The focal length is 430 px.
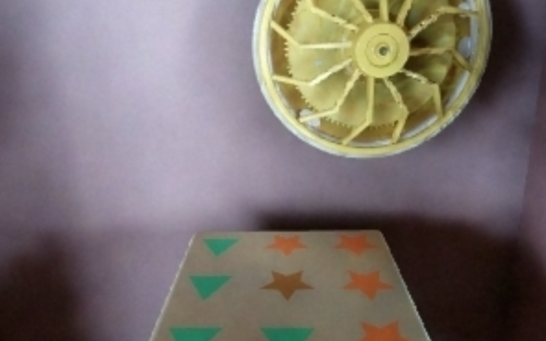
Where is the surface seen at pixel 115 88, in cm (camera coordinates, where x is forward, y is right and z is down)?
(12.2, -4.5, -2.3)

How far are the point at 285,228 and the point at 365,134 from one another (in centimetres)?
4.6

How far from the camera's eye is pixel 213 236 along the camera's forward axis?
0.366 feet

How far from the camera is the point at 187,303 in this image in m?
0.086

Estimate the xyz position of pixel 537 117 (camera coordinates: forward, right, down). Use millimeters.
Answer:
(119, 72, -14)

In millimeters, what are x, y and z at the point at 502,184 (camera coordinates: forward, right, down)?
(127, 66, 4)

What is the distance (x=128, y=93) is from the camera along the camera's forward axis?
122 mm

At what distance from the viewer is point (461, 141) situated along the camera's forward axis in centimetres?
12.3

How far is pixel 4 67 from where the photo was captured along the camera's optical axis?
0.398 feet

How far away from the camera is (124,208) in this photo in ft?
0.441

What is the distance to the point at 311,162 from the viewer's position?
127 millimetres

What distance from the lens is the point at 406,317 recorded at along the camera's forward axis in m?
0.080

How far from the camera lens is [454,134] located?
0.402ft
